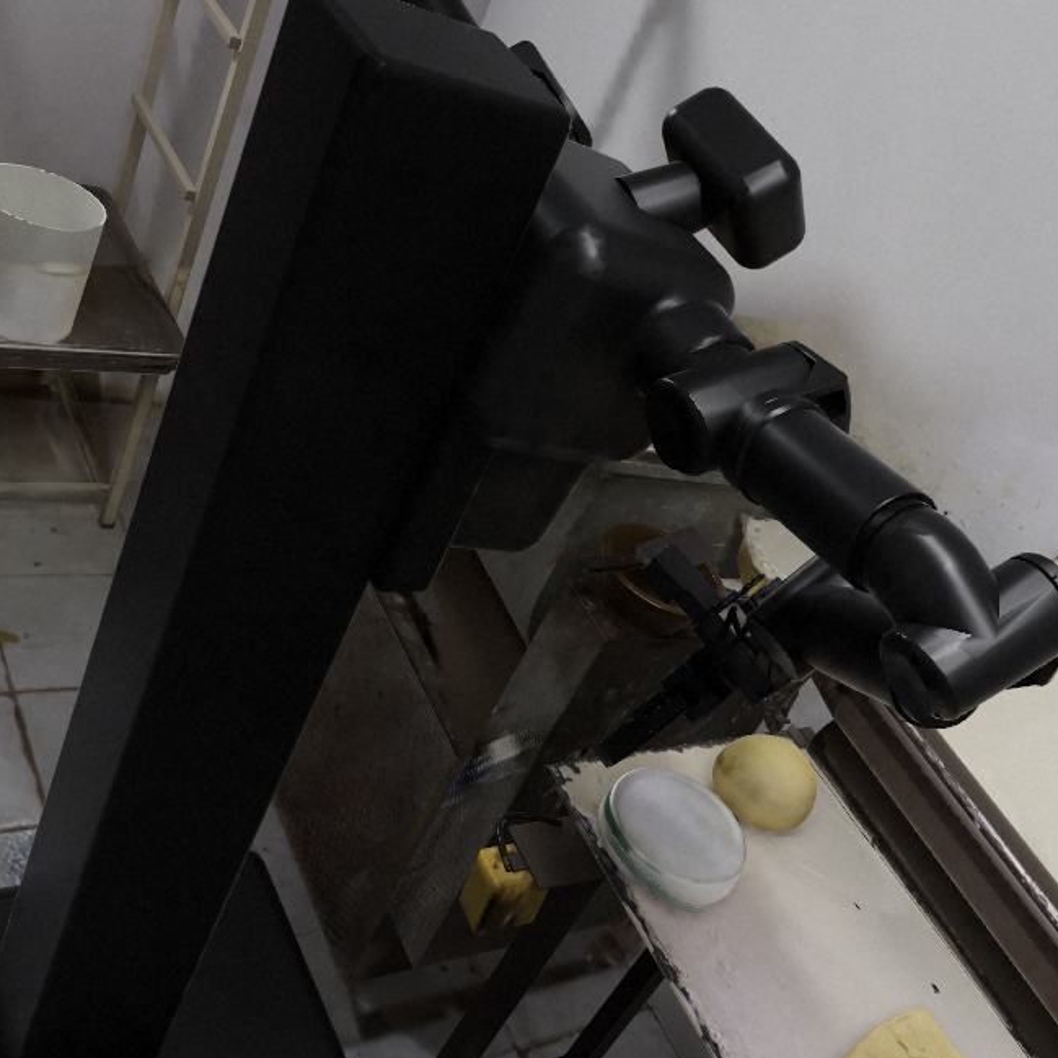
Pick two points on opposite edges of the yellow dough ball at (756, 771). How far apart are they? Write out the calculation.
Physical size ≈ 12.4 cm
Edges: (728, 744), (805, 820)
Size in the image = √((805 − 728)² + (820 − 744)²) = 108 px
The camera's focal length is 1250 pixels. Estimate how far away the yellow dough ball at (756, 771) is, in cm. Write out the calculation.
Depth = focal length × physical size / size in the image = 1250 × 12.4 / 108 = 143.5 cm
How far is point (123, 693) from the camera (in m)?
1.187
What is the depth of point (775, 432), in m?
0.951
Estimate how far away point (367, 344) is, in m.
0.991
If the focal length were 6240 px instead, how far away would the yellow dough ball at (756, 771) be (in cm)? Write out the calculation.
Depth = focal length × physical size / size in the image = 6240 × 12.4 / 108 = 716.4 cm
